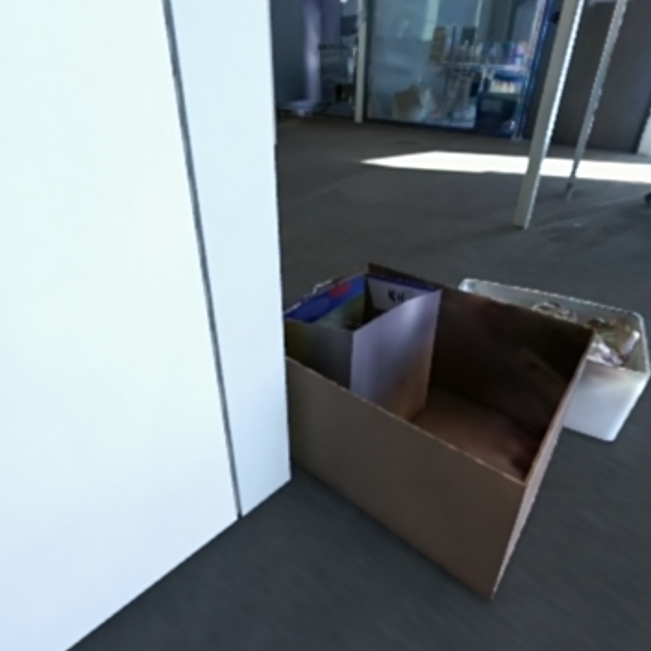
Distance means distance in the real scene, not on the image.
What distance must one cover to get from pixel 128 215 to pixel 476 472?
0.453 metres

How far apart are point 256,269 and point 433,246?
1.332 meters

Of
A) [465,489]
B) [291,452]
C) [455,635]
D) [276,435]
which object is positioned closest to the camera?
[465,489]

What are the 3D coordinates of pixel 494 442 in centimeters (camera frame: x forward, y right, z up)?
(83.8, 32.2, -22.2)

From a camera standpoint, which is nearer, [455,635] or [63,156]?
[63,156]

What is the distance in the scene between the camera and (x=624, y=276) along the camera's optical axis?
1509mm

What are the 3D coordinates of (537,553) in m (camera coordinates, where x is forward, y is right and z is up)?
(0.660, 0.315, -0.338)

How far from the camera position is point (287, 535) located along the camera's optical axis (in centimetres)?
67.8

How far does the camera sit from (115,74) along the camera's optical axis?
345 mm

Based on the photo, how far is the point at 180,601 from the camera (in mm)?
594

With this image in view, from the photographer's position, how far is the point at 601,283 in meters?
1.456

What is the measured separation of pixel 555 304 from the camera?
3.264ft

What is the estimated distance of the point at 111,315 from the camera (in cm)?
42.0

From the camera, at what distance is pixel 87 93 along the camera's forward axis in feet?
1.103

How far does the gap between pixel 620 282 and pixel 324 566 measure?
138.7 cm

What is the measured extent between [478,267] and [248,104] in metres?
1.288

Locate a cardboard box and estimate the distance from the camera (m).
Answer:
(442,485), 0.547 m

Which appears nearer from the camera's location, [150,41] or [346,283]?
[150,41]
